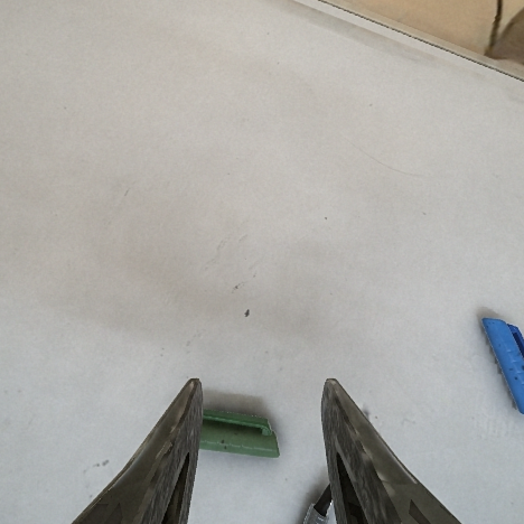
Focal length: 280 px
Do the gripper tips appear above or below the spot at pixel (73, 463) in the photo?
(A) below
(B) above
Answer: (B)
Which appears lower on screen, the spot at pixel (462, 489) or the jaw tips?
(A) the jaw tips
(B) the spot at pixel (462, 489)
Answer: (B)
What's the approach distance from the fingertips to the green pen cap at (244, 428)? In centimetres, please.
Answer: 2.4 cm
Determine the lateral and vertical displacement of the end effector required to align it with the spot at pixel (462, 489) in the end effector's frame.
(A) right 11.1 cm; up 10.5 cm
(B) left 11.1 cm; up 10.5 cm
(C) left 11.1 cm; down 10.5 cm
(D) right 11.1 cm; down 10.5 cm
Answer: (D)
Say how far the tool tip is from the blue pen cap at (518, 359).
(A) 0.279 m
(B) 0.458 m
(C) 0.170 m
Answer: (C)
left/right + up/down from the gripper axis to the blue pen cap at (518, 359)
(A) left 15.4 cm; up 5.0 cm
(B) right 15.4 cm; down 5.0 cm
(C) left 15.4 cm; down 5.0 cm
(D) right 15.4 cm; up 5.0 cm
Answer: (B)
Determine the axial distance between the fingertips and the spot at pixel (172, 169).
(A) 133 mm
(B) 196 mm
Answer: (A)
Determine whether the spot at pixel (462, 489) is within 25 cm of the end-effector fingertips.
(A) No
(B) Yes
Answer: (B)
